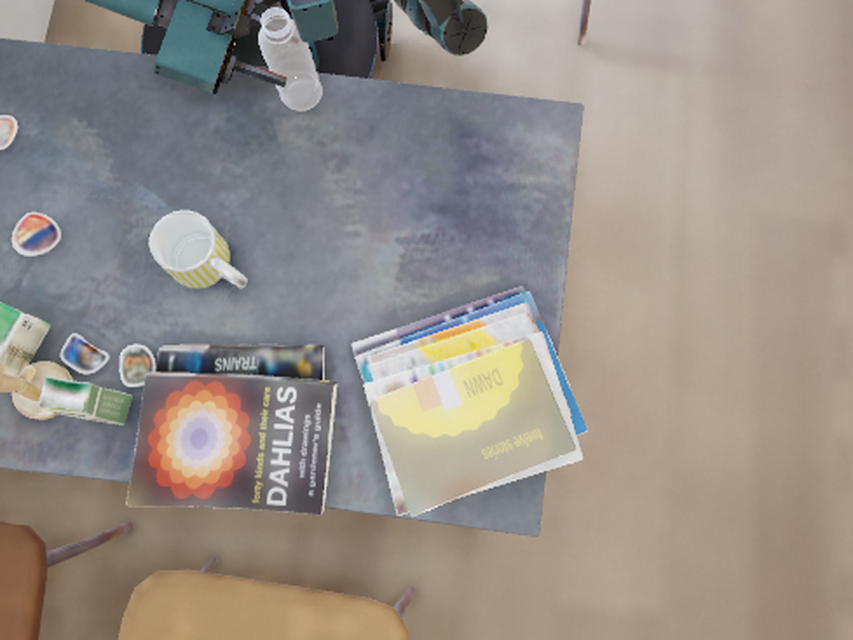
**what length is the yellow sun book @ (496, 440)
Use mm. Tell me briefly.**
Probably 201 mm.

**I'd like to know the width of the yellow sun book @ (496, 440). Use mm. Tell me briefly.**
About 139 mm across.

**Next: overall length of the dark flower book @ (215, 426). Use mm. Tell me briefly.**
235 mm or so.

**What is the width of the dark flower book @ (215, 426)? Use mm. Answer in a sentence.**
It measures about 157 mm.

